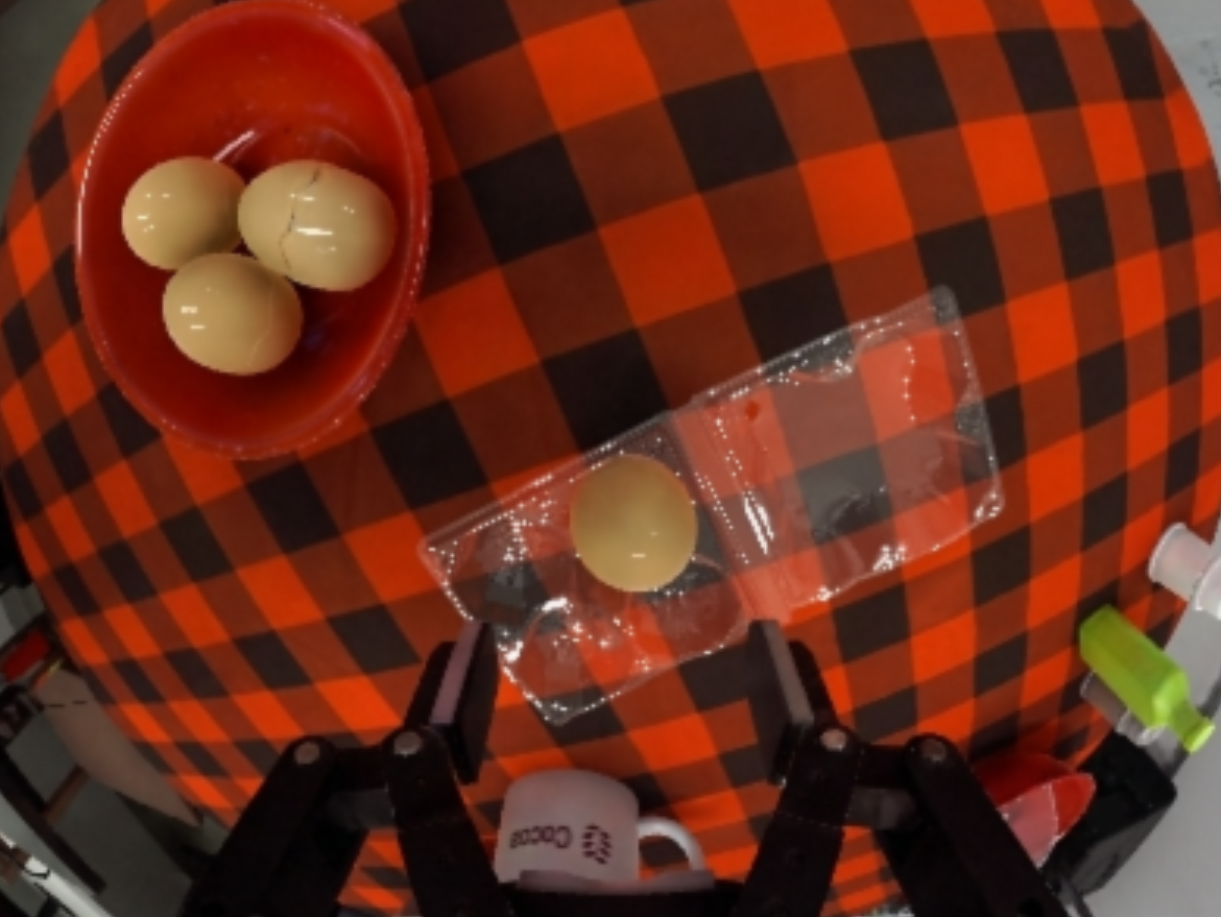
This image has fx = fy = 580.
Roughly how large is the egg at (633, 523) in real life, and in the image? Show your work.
Physical size: about 4.4 cm
Edges: (633, 460), (633, 590)
Size in the image = 590 - 460 = 130 px
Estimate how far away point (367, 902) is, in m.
0.366
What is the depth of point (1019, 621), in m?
0.269
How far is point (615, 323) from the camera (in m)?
0.220
